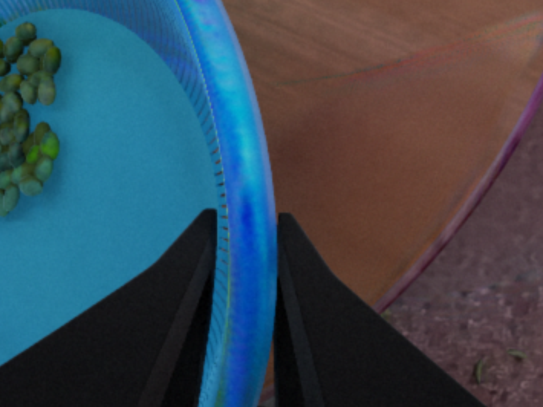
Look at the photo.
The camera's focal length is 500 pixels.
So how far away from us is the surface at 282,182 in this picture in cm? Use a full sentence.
The surface at 282,182 is at a depth of 22.4 cm.
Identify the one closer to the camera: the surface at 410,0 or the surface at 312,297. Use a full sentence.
Of the surface at 410,0 and the surface at 312,297, the one in front from the camera's view is the surface at 312,297.
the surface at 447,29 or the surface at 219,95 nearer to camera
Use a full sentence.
Out of the surface at 447,29 and the surface at 219,95, closest to the camera is the surface at 219,95.
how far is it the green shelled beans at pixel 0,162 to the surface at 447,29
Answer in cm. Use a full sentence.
A string stretched from the green shelled beans at pixel 0,162 to the surface at 447,29 would measure 22.0 cm.
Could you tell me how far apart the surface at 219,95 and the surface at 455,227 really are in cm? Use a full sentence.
The vector from the surface at 219,95 to the surface at 455,227 has a length of 14.2 cm.
